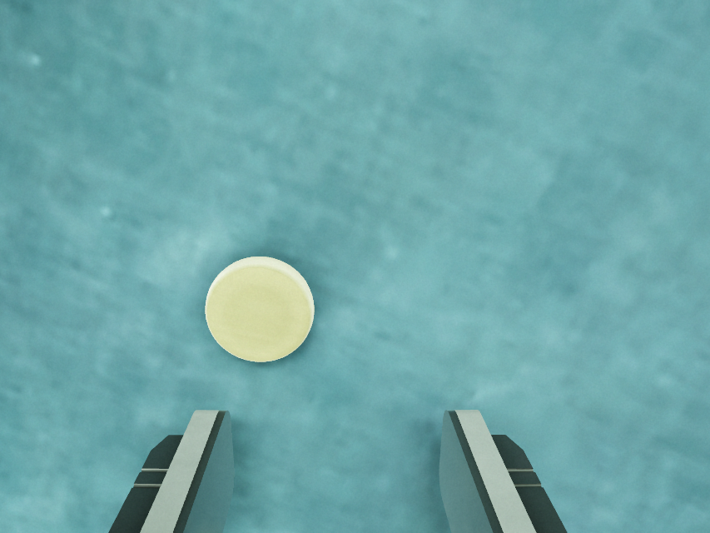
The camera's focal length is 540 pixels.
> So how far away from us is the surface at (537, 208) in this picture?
The surface at (537, 208) sits about 133mm away.
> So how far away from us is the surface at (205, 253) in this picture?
The surface at (205, 253) sits about 134mm away.
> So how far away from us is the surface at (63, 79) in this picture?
The surface at (63, 79) sits about 119mm away.
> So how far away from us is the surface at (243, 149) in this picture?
The surface at (243, 149) sits about 126mm away.
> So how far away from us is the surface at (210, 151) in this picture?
The surface at (210, 151) sits about 126mm away.
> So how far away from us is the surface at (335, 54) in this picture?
The surface at (335, 54) sits about 120mm away.
